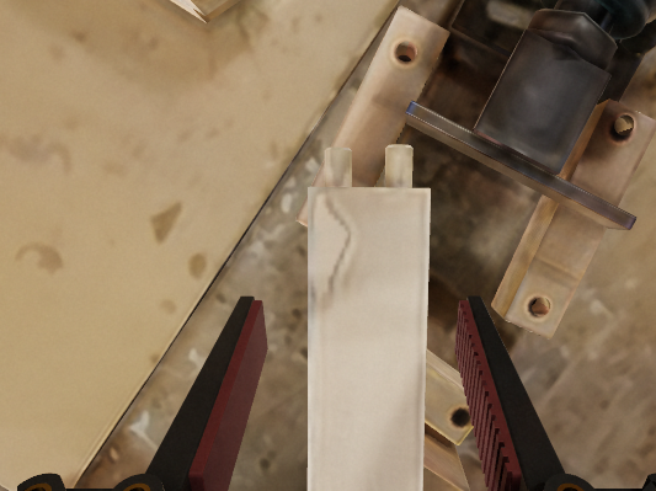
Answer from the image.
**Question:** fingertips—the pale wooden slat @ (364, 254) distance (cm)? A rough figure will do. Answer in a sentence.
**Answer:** The gap is 2 cm.

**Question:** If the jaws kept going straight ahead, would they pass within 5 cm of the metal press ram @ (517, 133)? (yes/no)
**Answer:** no

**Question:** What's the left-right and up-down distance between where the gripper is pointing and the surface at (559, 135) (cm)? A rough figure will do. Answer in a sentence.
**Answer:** Jog 8 cm right and 5 cm up.

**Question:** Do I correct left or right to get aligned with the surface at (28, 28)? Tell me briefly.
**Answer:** Hmm, left.

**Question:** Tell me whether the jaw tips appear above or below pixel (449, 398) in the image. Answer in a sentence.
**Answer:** The jaw tips appear above pixel (449, 398) in the image.

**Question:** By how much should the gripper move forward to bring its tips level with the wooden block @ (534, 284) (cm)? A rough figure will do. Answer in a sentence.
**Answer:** It's 5 cm.

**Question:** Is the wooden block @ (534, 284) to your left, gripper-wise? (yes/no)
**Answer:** no

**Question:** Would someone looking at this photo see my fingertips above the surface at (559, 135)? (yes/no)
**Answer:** No.

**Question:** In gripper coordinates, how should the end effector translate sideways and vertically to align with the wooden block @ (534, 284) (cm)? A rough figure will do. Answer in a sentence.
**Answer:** You'd move 8 cm right and 2 cm down.

